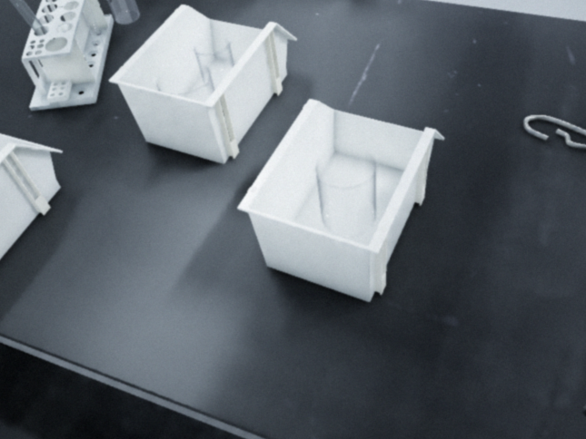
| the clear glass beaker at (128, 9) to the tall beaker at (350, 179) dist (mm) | 545 |
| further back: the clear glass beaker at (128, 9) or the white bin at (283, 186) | clear glass beaker |
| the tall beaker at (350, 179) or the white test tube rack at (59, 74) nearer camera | tall beaker |
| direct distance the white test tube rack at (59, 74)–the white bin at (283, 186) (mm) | 455 |
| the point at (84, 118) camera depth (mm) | 891 |
